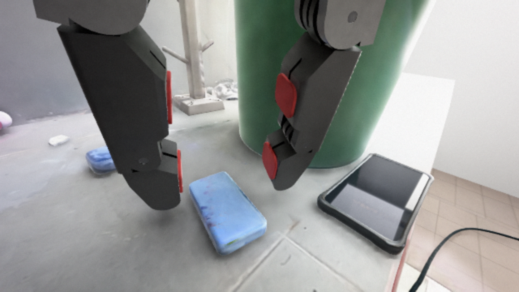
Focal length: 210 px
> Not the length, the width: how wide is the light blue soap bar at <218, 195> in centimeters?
5.1 cm
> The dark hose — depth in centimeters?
109.2 cm
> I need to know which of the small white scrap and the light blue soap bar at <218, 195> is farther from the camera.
The small white scrap
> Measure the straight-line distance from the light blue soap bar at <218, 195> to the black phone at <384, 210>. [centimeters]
18.3 cm
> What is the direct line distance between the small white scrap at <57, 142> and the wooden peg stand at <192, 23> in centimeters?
31.0 cm
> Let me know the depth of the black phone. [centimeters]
23.1 cm
